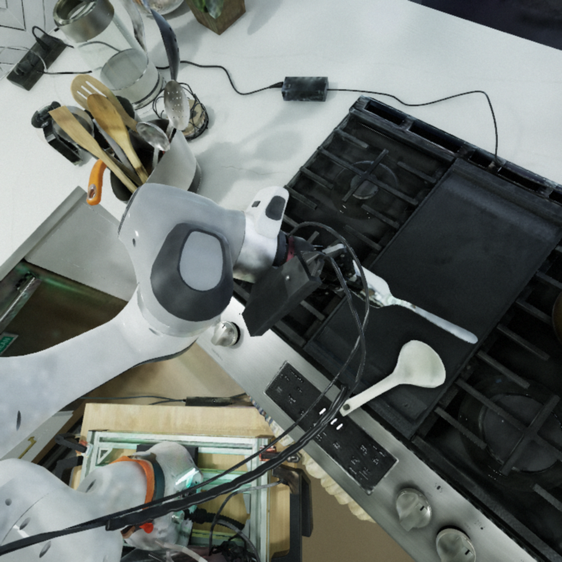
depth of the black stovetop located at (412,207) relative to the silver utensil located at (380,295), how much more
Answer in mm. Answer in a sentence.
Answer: Depth difference is 132 millimetres.
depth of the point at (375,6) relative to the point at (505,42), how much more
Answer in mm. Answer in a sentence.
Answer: Depth difference is 119 millimetres.
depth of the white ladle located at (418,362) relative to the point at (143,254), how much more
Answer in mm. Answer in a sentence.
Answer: Depth difference is 235 millimetres.
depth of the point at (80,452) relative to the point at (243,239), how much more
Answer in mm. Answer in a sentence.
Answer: Depth difference is 439 millimetres.
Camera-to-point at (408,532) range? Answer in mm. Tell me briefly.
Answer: 545 millimetres or so.
